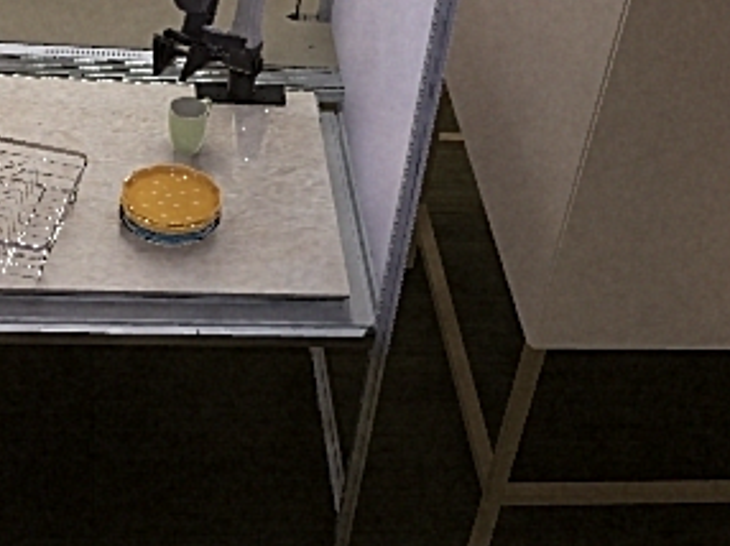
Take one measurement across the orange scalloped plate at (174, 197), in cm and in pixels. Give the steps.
True size ≈ 19.4 cm
Edges: (122, 195), (222, 195)
Size in pixels = 222 − 122 = 100 px
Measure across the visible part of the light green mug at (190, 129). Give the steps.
True size ≈ 12.4 cm
Edges: (190, 96), (190, 155)
Size in pixels = 155 − 96 = 59 px
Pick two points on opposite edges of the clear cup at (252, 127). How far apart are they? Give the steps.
True size ≈ 11.5 cm
Edges: (252, 107), (252, 160)
Size in pixels = 160 − 107 = 53 px
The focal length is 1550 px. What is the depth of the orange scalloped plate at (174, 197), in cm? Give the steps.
Depth = focal length × true size / size in pixels = 1550 × 19.4 / 100 = 300.7 cm
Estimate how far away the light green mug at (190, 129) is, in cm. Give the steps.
Depth = focal length × true size / size in pixels = 1550 × 12.4 / 59 = 325.8 cm
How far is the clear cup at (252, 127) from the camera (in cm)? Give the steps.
Depth = focal length × true size / size in pixels = 1550 × 11.5 / 53 = 336.3 cm
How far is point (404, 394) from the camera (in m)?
3.92
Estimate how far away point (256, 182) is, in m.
3.22
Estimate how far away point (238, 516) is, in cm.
353.4
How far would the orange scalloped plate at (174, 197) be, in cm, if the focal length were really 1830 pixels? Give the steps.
Depth = focal length × true size / size in pixels = 1830 × 19.4 / 100 = 355.0 cm
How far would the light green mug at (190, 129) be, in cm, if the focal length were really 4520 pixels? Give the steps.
Depth = focal length × true size / size in pixels = 4520 × 12.4 / 59 = 950.0 cm
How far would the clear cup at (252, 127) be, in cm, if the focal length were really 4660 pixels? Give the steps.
Depth = focal length × true size / size in pixels = 4660 × 11.5 / 53 = 1011.1 cm
